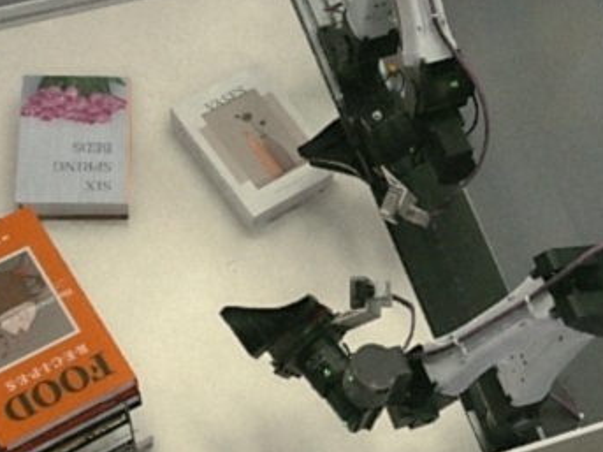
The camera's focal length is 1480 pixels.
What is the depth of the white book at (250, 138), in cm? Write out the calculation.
Physical span ≈ 22.5 cm
Opposite edges: (211, 86), (300, 205)
Apparent span = √((300 - 211)² + (205 - 86)²) = 149 px
Distance from the camera = focal length × physical span / apparent span = 1480 × 22.5 / 149 = 223.5 cm
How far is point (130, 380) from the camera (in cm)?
176.0
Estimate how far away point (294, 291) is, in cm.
210.0
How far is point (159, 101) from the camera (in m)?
2.228
